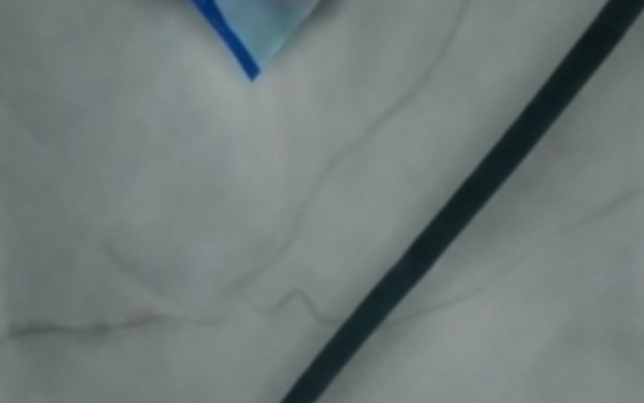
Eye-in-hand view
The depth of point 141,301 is 16 inches.
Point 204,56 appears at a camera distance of 16 inches.
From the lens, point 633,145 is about 15 inches away.
